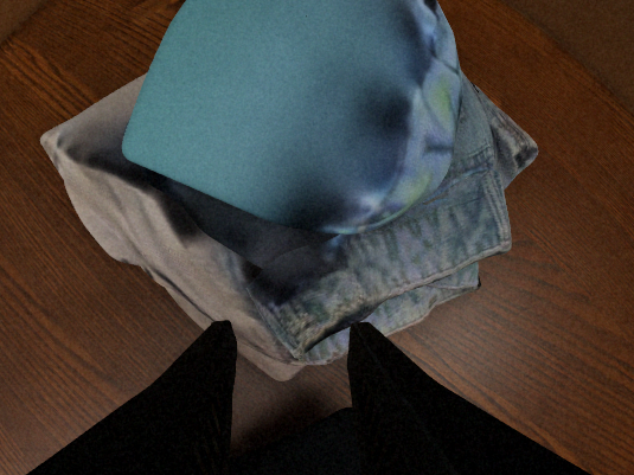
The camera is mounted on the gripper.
The distance between the lens and pixel (622, 15) is 0.254m.
The camera sees the light blue folded clothes @ (288, 122) at a depth of 0.176m.
Subtracting the depth of pixel (181, 238) from that of pixel (494, 66) gives 0.127m.
Pixel (565, 246) has a depth from the camera of 0.284m.
Comparing pixel (66, 380) and pixel (382, 398), the more distant object is pixel (66, 380).
